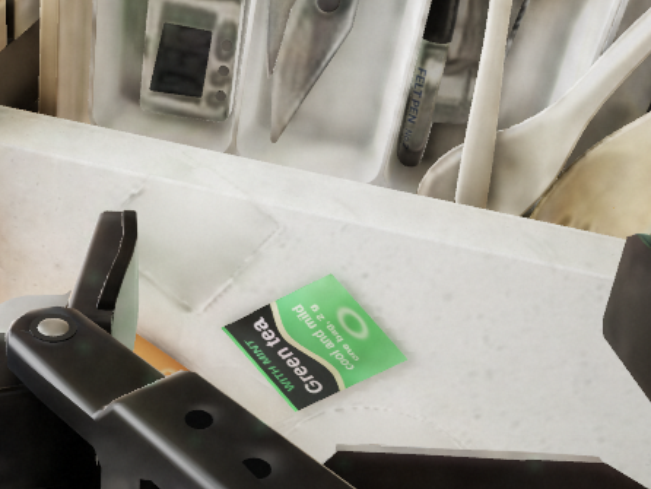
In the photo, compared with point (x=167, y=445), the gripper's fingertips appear higher.
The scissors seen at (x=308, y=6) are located 342 mm from the end effector's fingertips.
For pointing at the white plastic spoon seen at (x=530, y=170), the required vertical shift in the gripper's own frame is down.
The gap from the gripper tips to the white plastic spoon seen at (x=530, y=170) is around 374 mm.
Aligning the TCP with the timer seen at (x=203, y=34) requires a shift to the left.
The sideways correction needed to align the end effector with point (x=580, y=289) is 142 mm right.
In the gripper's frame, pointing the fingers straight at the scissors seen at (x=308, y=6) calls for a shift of 21 mm right and 24 mm down.
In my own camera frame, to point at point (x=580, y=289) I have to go down.
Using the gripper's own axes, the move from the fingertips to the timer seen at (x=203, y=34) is 38 mm left, 50 mm down and 382 mm forward.
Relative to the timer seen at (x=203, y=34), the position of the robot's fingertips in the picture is lower.
